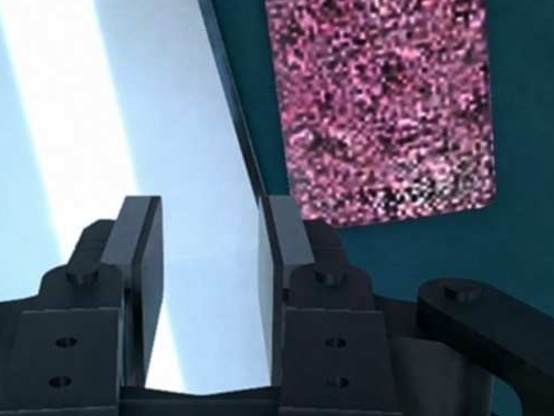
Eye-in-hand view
depth at point <60, 215>:
0.255m.
measured depth of point <262, 79>:
0.251m.
point <278, 201> camera depth:
0.173m.
additional distance point <226, 283> beyond point <372, 392>:
0.167m.
front-most of point <397, 79>, point <385, 390>:
Point <385, 390>.
point <226, 283> / point <385, 390> distance:
0.168m.
